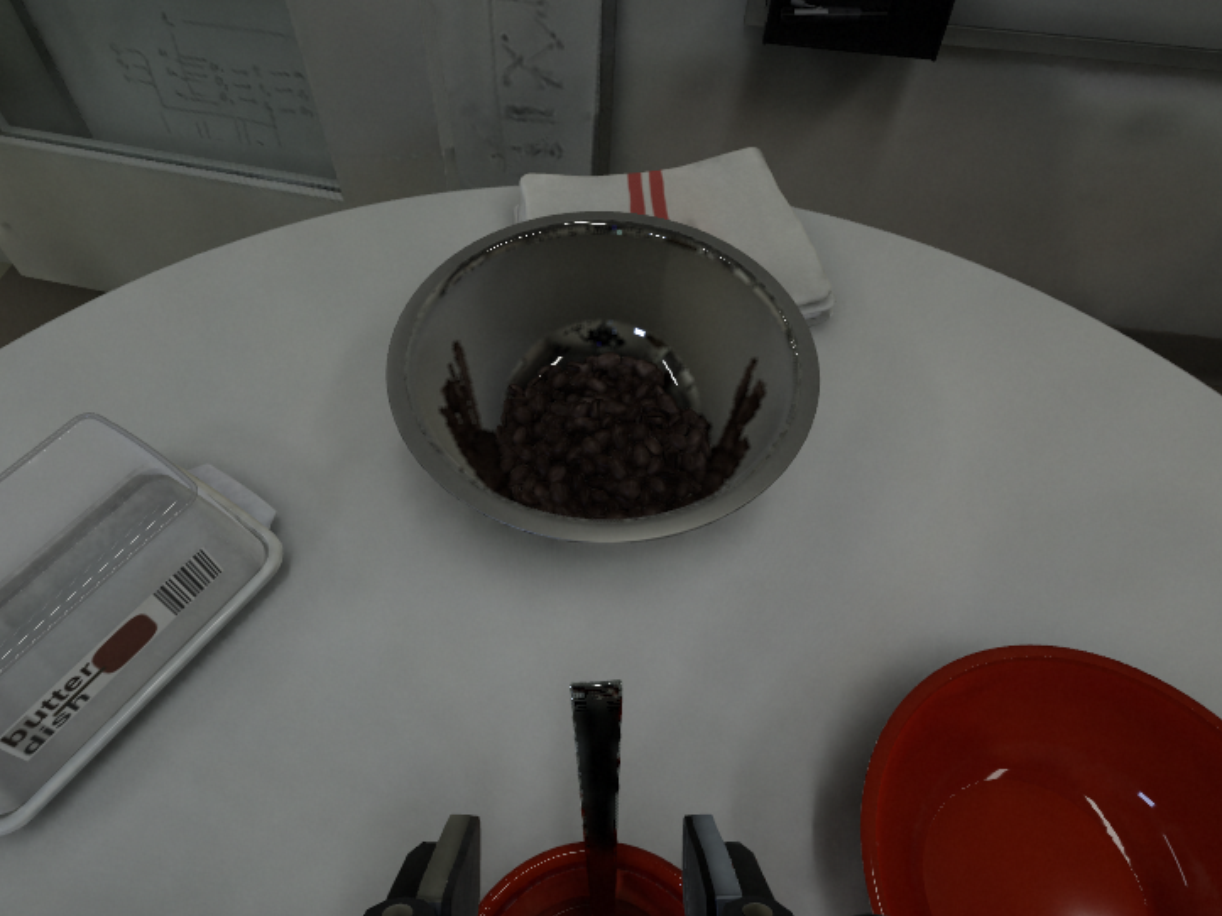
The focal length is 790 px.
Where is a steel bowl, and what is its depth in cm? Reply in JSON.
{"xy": [600, 274], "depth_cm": 43.8}
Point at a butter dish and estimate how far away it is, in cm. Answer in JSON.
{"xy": [0, 605], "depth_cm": 29.4}
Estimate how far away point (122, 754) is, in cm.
34.2
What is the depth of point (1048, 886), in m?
0.311
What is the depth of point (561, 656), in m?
0.368
